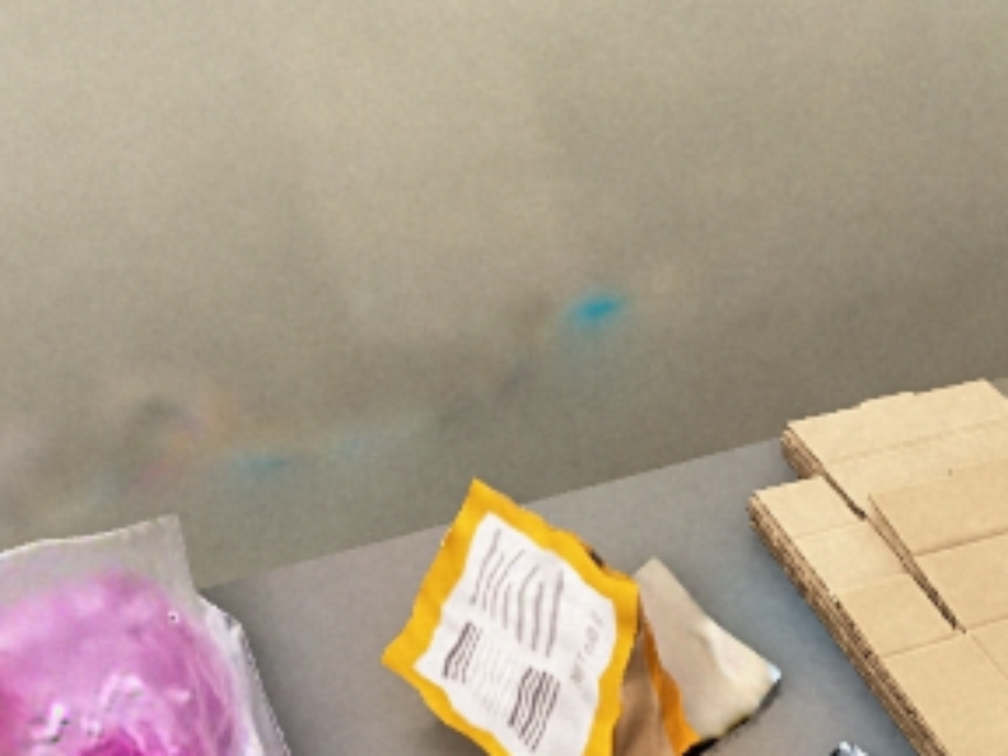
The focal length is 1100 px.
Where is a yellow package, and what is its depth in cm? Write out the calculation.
Position in the image: (568, 659)
Opposite edges: (474, 741), (619, 574)
Apparent size = √((619 − 474)² + (741 − 574)²) = 221 px
Actual size ≈ 8.1 cm
Depth = focal length × actual size / apparent size = 1100 × 8.1 / 221 = 40.3 cm
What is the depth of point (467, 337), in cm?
84.6
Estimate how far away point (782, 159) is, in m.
0.874
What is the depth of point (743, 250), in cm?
90.7
